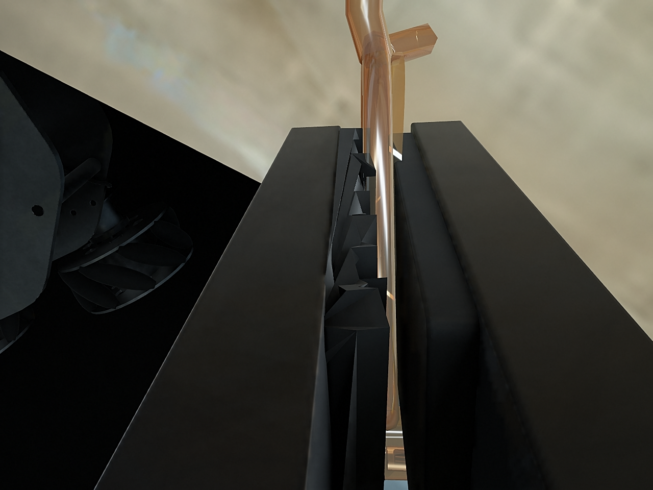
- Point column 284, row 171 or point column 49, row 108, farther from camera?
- point column 49, row 108
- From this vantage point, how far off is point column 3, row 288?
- 63.9 centimeters
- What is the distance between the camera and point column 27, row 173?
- 58.3 centimeters
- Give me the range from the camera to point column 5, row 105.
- 55.4 centimeters
